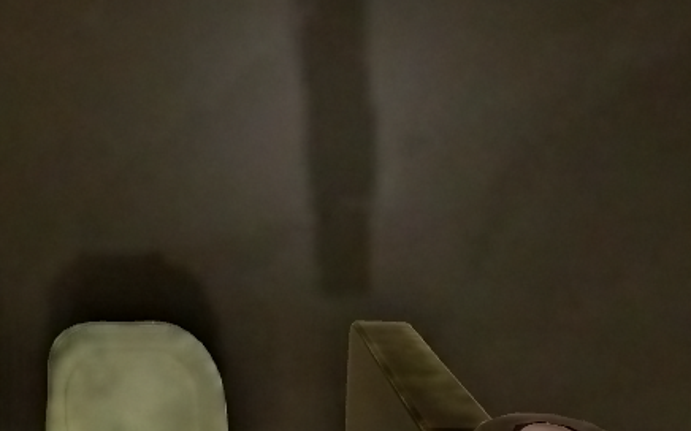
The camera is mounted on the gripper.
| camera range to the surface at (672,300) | 0.141 meters |
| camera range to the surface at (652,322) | 0.141 meters |
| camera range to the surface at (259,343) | 0.131 meters |
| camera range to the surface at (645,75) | 0.135 meters |
